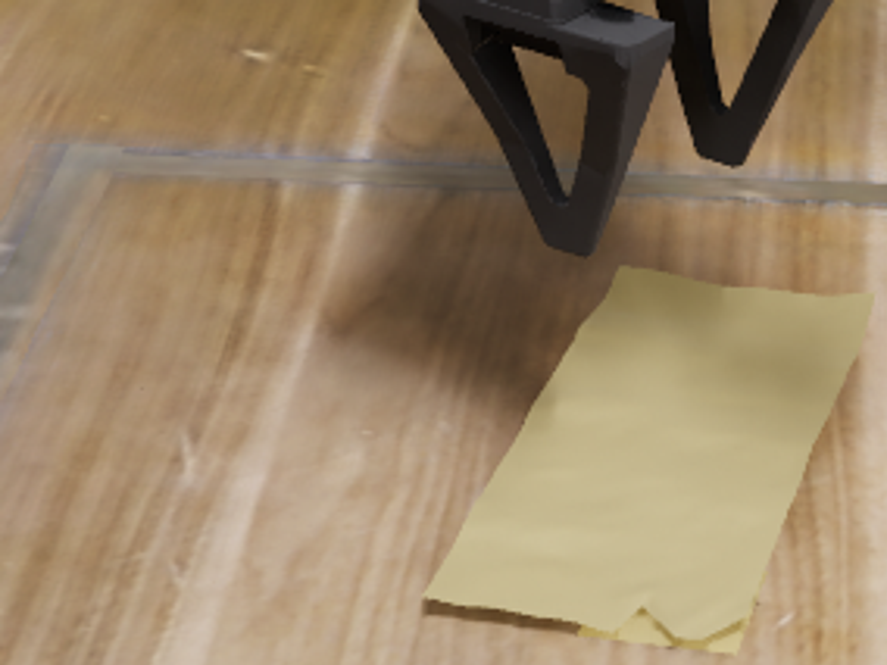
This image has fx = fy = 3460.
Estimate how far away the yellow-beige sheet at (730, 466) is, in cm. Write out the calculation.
True size ≈ 2.8 cm
Endpoints: (678, 459), (780, 474)
Apparent size = √((780 - 678)² + (474 - 459)²) = 103 px
Depth = focal length · true size / apparent size = 3460 · 2.8 / 103 = 94.1 cm
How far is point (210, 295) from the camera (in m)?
1.04
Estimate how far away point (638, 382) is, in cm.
98.9
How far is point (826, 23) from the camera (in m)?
1.26
